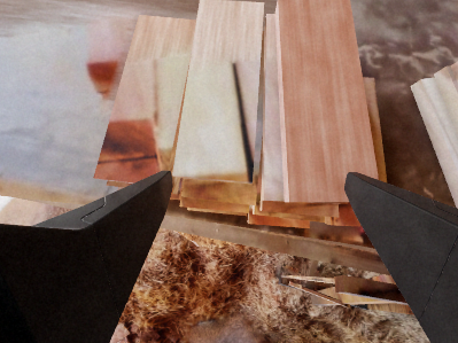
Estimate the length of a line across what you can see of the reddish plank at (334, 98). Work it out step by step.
Real span ≈ 7.5 cm
Edges: (279, 102), (366, 97)
Apparent span = sqrt((366 - 279)^2 + (102 - 97)^2) = 87 px
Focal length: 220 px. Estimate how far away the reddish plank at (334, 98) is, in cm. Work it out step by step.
Depth = focal length * real span / apparent span = 220 * 7.5 / 87 = 19.0 cm
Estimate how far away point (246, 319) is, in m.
0.846
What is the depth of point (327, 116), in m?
0.188
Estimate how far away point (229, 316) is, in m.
0.836
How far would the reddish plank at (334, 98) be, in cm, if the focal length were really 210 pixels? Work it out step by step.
Depth = focal length * real span / apparent span = 210 * 7.5 / 87 = 18.1 cm
